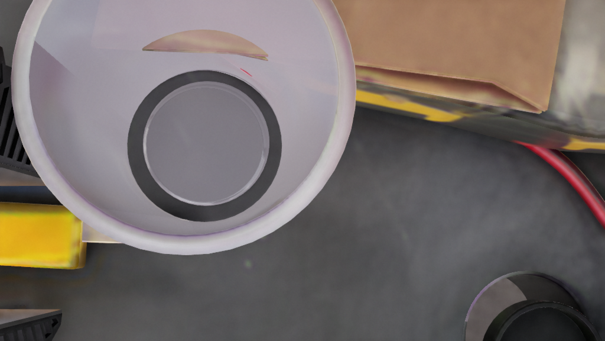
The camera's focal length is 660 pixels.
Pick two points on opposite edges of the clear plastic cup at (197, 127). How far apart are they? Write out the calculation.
True size ≈ 6.5 cm
Endpoints: (17, 127), (351, 127)
Size in pixels = 351 − 17 = 334 px
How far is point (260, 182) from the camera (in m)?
0.232
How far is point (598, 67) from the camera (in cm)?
21.4
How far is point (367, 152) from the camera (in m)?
0.237
